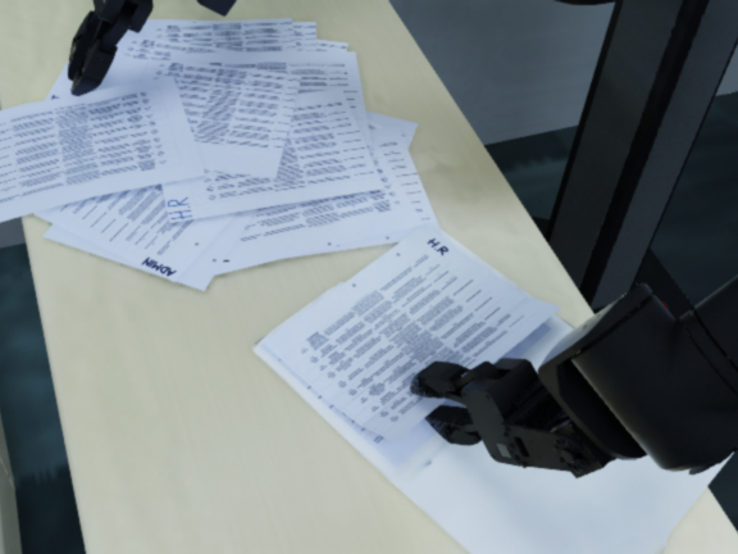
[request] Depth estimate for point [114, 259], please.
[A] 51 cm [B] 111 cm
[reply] [B] 111 cm
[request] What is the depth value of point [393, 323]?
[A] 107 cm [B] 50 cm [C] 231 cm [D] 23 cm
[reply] [A] 107 cm
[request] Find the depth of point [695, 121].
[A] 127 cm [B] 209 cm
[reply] [A] 127 cm
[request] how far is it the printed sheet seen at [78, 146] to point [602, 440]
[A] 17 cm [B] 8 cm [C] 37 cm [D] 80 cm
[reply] [D] 80 cm
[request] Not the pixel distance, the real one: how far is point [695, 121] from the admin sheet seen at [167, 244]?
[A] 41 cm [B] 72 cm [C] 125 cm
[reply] [B] 72 cm
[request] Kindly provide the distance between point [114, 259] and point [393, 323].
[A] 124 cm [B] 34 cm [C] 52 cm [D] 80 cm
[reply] [B] 34 cm
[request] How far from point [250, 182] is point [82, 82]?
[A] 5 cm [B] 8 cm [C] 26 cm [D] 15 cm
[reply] [C] 26 cm
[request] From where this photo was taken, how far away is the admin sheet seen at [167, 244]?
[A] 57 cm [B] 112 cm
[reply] [B] 112 cm
